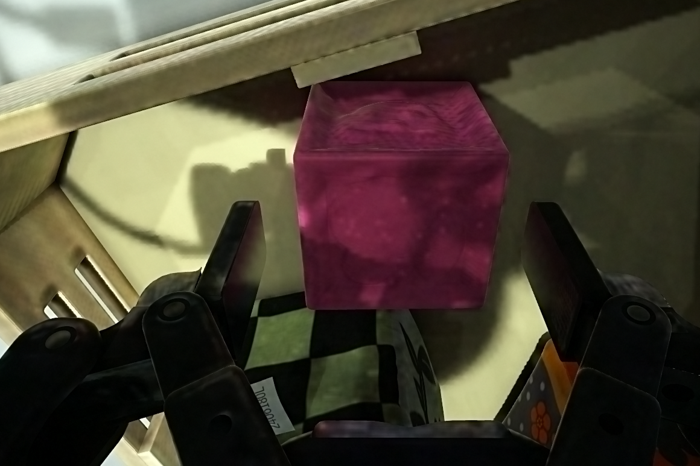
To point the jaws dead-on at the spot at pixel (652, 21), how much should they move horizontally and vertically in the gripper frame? Right: 84 mm / up: 46 mm.
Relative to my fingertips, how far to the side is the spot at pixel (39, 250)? Left: 122 mm.
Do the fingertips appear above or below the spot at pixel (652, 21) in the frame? Below.
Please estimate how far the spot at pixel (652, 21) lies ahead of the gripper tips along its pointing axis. 39 mm.
